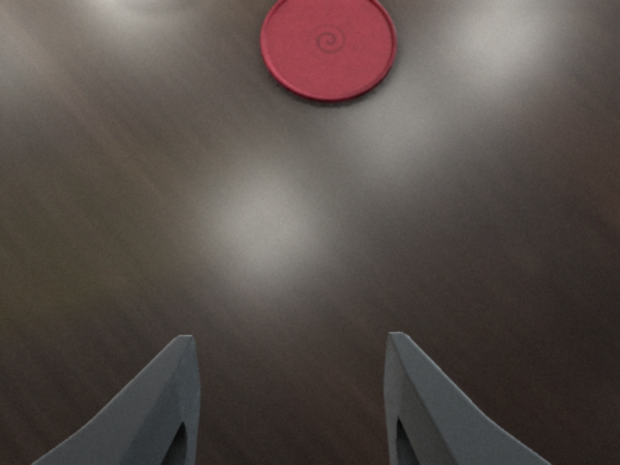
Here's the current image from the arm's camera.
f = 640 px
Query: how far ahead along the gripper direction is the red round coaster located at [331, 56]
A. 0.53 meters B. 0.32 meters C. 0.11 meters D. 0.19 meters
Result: B
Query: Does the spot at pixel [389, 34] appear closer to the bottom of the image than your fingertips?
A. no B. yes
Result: A
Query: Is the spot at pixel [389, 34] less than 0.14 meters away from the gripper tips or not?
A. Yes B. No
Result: B
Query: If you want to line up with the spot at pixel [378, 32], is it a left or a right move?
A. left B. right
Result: B
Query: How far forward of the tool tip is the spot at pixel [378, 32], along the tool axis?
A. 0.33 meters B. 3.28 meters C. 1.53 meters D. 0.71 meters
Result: A
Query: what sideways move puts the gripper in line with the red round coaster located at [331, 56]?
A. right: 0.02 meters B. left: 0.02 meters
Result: A
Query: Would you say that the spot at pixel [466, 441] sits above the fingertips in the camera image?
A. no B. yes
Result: A
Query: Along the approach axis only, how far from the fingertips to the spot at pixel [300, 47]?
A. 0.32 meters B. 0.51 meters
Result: A
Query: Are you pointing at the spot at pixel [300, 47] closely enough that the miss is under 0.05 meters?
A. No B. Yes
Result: B
